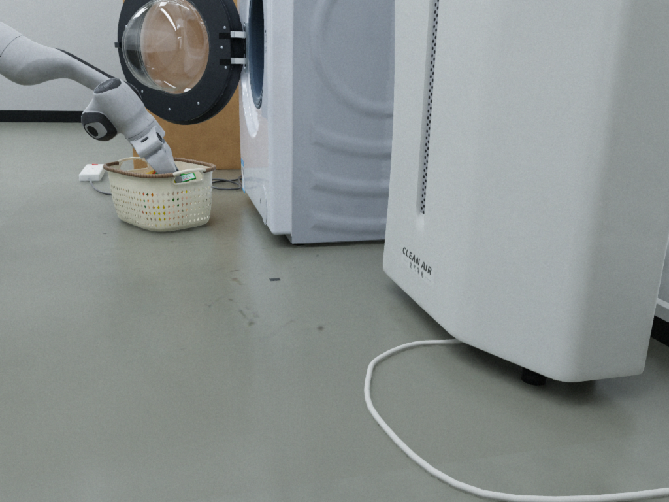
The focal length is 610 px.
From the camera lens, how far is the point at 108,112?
1.481 metres

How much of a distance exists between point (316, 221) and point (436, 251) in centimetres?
55.0

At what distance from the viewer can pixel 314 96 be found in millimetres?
1374

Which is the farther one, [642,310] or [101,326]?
[101,326]

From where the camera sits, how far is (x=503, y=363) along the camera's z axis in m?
0.911

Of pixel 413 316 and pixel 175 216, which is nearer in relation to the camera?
pixel 413 316

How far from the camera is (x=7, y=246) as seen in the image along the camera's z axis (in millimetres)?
1416

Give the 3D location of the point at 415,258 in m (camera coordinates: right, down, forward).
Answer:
(0.137, 0.013, 1.030)

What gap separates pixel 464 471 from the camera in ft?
2.172

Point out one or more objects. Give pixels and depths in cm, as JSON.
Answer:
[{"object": "cream laundry basket", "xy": [136, 176], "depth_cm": 150.3}, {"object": "power strip", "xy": [87, 172], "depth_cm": 220.4}]

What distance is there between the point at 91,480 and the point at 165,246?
0.869 m

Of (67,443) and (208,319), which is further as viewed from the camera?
(208,319)

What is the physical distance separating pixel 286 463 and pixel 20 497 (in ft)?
0.868

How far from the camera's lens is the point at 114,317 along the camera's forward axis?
3.402ft

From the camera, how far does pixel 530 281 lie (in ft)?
2.592

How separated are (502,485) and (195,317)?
1.945ft

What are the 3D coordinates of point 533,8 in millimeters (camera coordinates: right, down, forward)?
(235, -287, 725)

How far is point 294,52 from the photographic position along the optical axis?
4.385 ft
